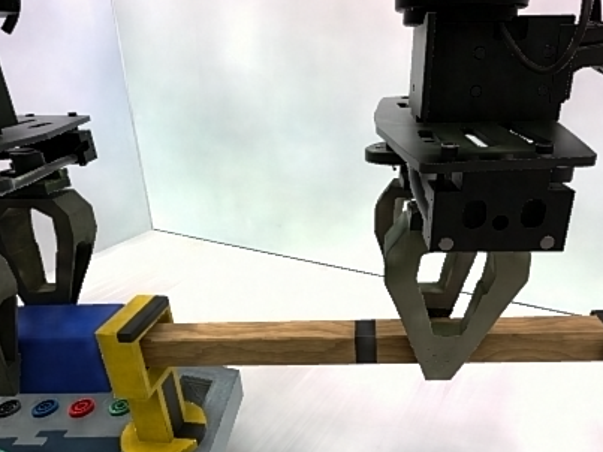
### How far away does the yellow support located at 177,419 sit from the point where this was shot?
24.9 centimetres.

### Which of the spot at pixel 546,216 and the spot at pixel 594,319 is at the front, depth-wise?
The spot at pixel 546,216.

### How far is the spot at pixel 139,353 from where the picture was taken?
21.7 centimetres.

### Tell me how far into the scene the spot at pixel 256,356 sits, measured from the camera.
22.0 centimetres.

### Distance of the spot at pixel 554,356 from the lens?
20.0 centimetres.

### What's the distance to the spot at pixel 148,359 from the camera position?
22.9 centimetres.

